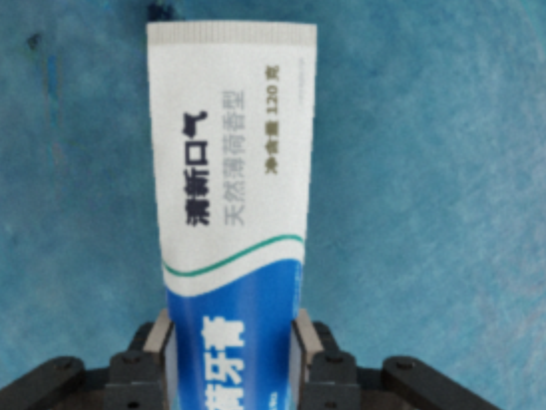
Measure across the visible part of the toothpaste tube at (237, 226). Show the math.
Physical span ≈ 4.8 cm
Opposite edges: (159, 226), (306, 226)
Span in pixels = 306 - 159 = 147 px
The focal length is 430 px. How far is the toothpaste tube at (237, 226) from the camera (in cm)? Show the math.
Depth = focal length · physical span / span in pixels = 430 · 4.8 / 147 = 14.0 cm
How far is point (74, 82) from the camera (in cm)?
19.0
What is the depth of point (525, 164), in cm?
19.9
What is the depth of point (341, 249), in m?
0.207
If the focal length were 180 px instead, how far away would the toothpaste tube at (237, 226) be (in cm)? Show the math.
Depth = focal length · physical span / span in pixels = 180 · 4.8 / 147 = 5.9 cm
